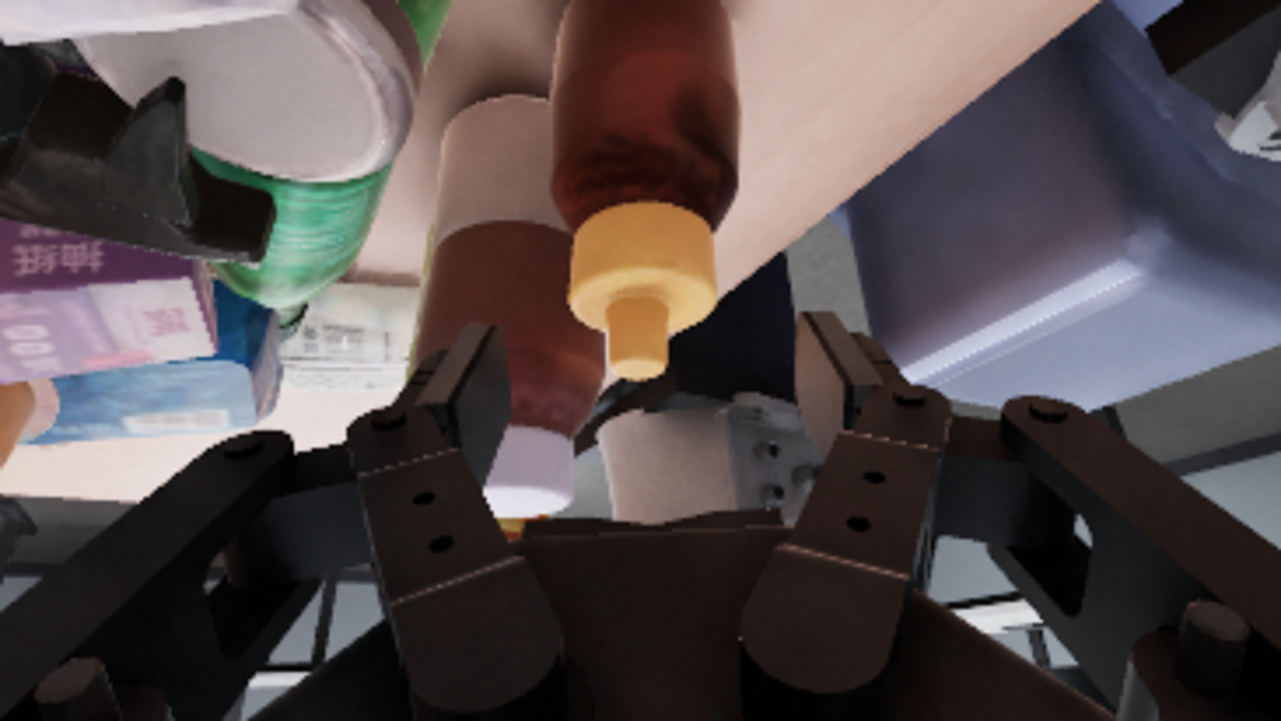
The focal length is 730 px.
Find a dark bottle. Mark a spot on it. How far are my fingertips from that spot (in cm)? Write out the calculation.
Where the fingertips would meet: at (652, 365), depth ≈ 15.4 cm
Dark bottle: at (656, 103), depth ≈ 20.0 cm
Forward = object depth - fingertip depth = 20.0 - 15.4 = 4.6 cm
Right of the fingertips ≈ 0.0 cm
Down from the fingertips ≈ -6.5 cm
Straight-line distance = √(forward² + right² + down²) = √(4.6² + 0.0² + (-6.5)²) = 8.0 cm
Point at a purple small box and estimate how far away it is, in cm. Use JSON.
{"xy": [43, 327], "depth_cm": 21.6}
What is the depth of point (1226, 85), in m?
0.262
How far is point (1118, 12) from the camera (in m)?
0.423
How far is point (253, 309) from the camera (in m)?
0.293
